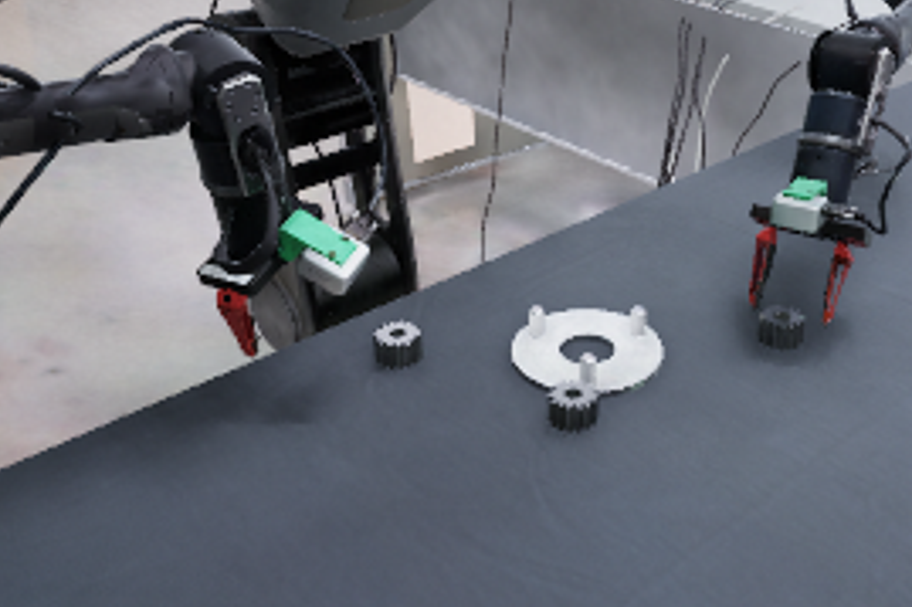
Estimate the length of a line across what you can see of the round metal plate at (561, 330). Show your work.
True span: about 13.4 cm
Edges: (511, 352), (660, 352)
Apparent span = 660 - 511 = 149 px
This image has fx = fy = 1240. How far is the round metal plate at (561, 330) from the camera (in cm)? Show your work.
Distance from the camera = focal length * true span / apparent span = 1240 * 13.4 / 149 = 111.5 cm
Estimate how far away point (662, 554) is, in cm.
89.9
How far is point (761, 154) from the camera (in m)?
1.547
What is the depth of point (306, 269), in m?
0.972
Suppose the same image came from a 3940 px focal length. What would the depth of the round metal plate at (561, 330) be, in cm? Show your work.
Distance from the camera = focal length * true span / apparent span = 3940 * 13.4 / 149 = 354.3 cm
